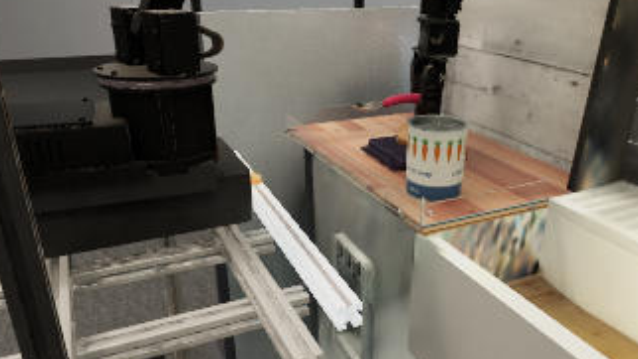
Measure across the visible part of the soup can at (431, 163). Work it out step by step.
Physical size: about 6.0 cm
Edges: (406, 162), (463, 166)
Size in the image = sqrt((463 - 406)^2 + (166 - 162)^2) = 57 px
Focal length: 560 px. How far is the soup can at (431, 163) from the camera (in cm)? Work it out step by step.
Depth = focal length * physical size / size in the image = 560 * 6.0 / 57 = 58.9 cm
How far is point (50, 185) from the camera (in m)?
0.429
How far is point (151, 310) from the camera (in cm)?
131.0
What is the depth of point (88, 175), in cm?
43.7
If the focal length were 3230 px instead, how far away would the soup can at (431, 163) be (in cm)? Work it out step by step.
Depth = focal length * physical size / size in the image = 3230 * 6.0 / 57 = 340.0 cm
